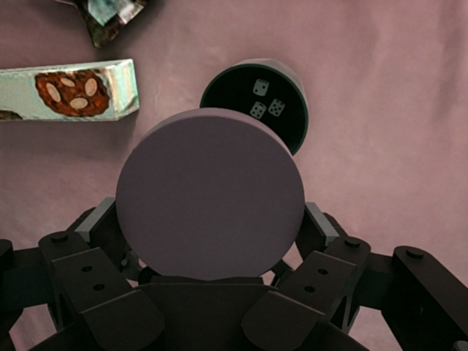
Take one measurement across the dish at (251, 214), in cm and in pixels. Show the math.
Physical size ~ 7.9 cm
Edge pixels: (115, 194), (304, 194)
Apparent size = 304 - 115 = 189 px
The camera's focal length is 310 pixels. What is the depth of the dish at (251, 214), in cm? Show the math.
Depth = focal length * physical size / apparent size = 310 * 7.9 / 189 = 13.0 cm
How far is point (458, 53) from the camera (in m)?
0.23
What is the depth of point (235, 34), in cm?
25.9
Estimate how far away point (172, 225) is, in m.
0.14
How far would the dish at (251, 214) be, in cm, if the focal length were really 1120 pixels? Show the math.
Depth = focal length * physical size / apparent size = 1120 * 7.9 / 189 = 46.8 cm
